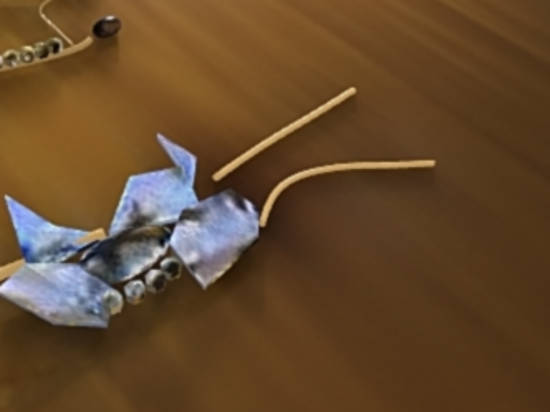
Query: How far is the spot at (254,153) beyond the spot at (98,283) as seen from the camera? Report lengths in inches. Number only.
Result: 0.8
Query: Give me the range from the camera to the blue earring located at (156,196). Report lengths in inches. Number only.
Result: 4.0
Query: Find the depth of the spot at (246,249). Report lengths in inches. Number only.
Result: 3.8
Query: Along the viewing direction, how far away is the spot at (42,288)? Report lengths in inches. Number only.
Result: 3.4
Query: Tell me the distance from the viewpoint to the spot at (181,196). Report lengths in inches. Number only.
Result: 4.0
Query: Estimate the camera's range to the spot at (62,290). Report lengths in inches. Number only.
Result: 3.5
